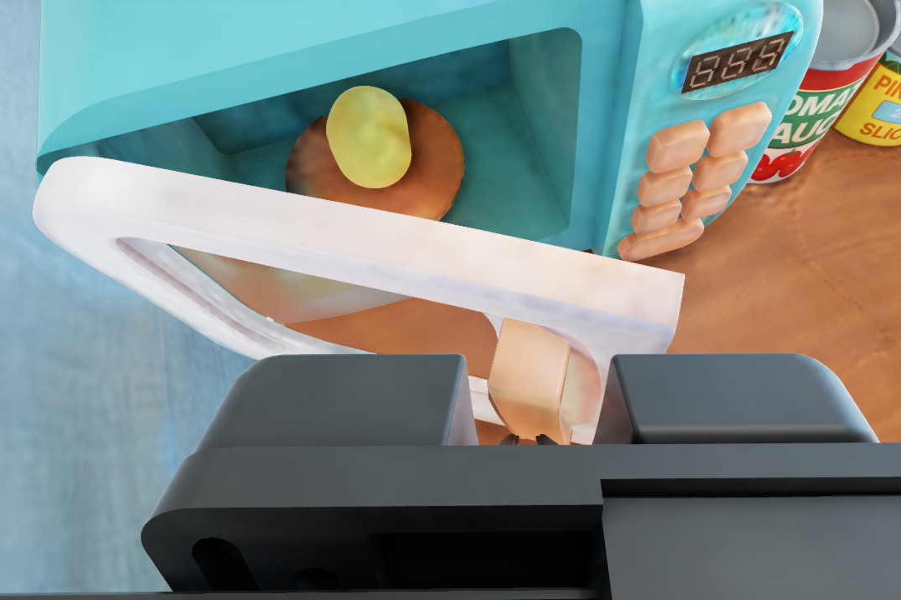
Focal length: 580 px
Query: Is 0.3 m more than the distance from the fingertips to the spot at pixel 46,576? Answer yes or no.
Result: yes
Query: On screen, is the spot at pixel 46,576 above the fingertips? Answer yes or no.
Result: no
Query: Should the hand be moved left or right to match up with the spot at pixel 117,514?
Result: left
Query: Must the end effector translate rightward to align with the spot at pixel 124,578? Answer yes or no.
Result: no
